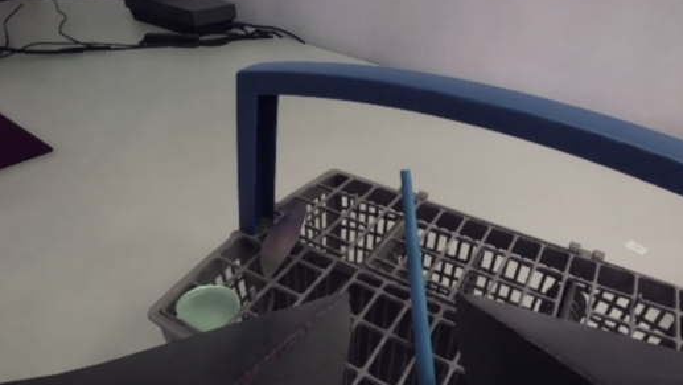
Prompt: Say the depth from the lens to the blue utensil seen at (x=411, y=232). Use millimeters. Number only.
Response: 159

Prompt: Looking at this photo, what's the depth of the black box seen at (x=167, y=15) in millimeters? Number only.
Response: 983

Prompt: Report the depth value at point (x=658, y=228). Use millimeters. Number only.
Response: 447

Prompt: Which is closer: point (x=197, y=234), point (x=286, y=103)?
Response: point (x=197, y=234)

